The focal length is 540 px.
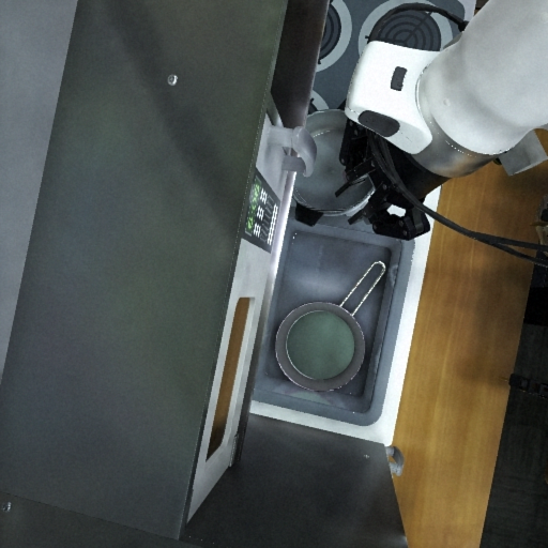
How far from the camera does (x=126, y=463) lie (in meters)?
0.34

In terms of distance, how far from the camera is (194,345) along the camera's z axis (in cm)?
33.8

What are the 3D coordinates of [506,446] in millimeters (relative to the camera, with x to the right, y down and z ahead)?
(603, 448, 1399)

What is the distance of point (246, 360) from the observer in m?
0.47

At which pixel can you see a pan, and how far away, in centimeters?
(323, 340), 76.1 centimeters

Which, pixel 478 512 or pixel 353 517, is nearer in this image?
pixel 353 517

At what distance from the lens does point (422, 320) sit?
1.19 meters

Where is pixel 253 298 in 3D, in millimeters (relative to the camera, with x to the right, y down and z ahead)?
(-18, 20, 458)

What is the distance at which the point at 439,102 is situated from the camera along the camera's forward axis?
1.239 ft

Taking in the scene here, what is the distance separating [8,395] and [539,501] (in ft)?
4.69

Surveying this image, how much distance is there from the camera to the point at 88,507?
1.128 feet

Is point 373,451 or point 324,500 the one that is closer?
point 324,500

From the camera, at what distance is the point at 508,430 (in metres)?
1.40

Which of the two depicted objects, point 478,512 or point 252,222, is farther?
point 478,512

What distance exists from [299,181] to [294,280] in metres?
0.15

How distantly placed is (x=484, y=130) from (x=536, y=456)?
4.202 feet

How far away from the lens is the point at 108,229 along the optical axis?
1.147 ft

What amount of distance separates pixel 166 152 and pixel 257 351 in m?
0.22
